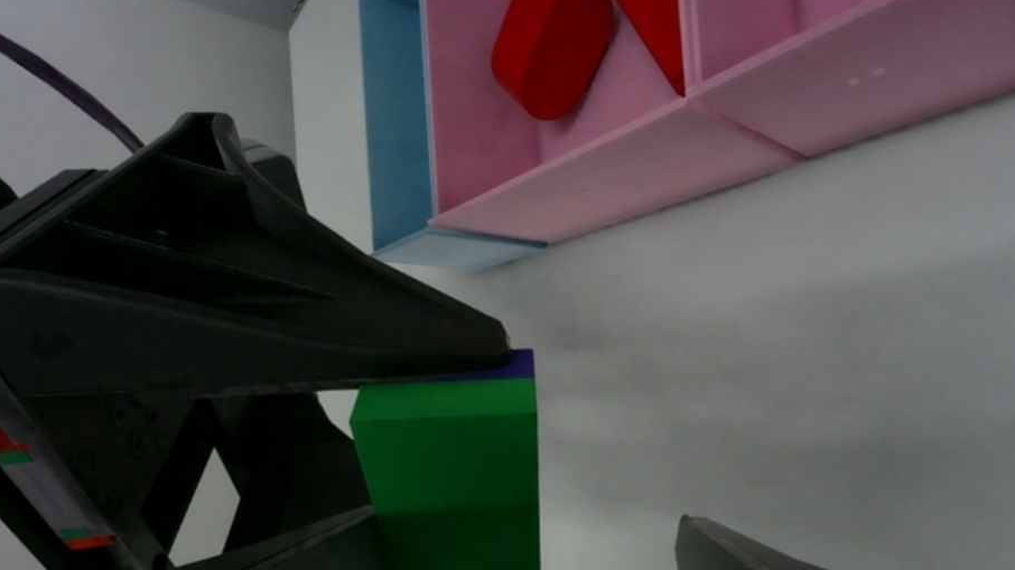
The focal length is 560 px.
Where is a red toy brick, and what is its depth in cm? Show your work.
Location: (552, 59)
Endpoints: (490, 58), (603, 58)
Size in the image = 603 - 490 = 113 px
Physical size ≈ 5.6 cm
Distance = focal length × physical size / size in the image = 560 × 5.6 / 113 = 27.8 cm
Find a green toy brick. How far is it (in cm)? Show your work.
Location: (446, 501)
Endpoints: (372, 502), (538, 495)
Size in the image = √((538 - 372)² + (502 - 495)²) = 166 px
Physical size ≈ 3.2 cm
Distance = focal length × physical size / size in the image = 560 × 3.2 / 166 = 10.8 cm
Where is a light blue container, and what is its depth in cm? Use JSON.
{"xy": [401, 185], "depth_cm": 34.0}
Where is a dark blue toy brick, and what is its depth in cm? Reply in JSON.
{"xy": [523, 371], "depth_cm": 10.4}
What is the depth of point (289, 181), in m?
0.209
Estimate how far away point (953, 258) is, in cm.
17.7
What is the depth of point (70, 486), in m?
0.102
